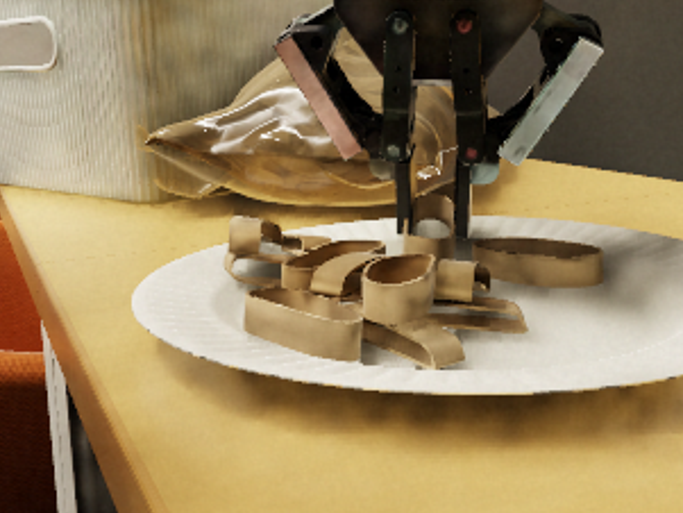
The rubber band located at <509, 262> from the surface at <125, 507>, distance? Between the rubber band located at <509, 262> and the surface at <125, 507>, the distance is 19.3 cm.
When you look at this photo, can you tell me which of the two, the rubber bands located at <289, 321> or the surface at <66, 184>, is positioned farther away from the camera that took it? Between the rubber bands located at <289, 321> and the surface at <66, 184>, the greater distance from the camera belongs to the surface at <66, 184>.
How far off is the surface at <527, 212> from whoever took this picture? The camera depth at the surface at <527, 212> is 53.6 cm.
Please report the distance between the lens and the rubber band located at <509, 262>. The depth of the rubber band located at <509, 262> is 36.0 cm.
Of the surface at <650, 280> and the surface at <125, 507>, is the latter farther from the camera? nope
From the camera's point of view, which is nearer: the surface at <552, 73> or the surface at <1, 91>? In this photo, of the surface at <552, 73> and the surface at <1, 91>, the one closer to the camera is the surface at <552, 73>.
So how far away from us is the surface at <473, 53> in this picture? The estimated depth of the surface at <473, 53> from the camera is 34.6 cm.
